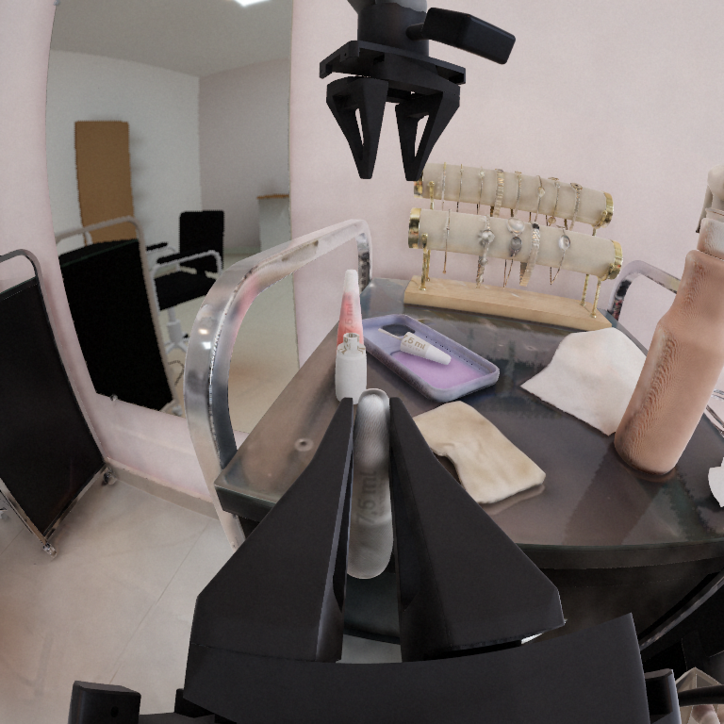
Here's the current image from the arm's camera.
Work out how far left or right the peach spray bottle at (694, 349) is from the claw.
18.8 cm to the right

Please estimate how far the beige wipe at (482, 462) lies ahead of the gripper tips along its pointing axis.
around 3.4 cm

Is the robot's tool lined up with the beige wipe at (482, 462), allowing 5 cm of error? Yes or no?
no

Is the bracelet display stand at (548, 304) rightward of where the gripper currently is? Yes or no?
yes

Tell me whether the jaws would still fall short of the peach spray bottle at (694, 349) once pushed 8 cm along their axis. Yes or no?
no

